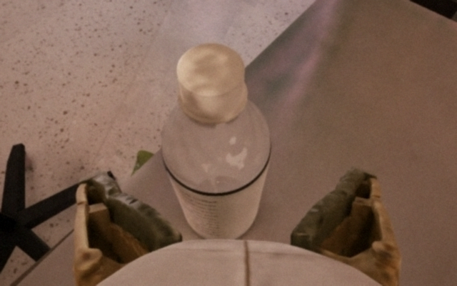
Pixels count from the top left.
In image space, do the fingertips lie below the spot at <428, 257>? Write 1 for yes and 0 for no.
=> 0
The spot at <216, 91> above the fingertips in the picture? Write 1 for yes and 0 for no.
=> 1
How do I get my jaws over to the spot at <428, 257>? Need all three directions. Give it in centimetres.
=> right: 17.8 cm, down: 11.7 cm, forward: 6.0 cm
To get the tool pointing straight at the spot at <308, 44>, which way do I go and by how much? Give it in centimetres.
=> right: 10.0 cm, up: 4.5 cm
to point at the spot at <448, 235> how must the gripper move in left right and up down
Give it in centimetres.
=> right: 20.2 cm, down: 10.5 cm
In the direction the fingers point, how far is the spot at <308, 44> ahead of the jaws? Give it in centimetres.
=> ~25.7 cm
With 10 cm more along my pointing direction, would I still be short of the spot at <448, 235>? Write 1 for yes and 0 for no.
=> 0
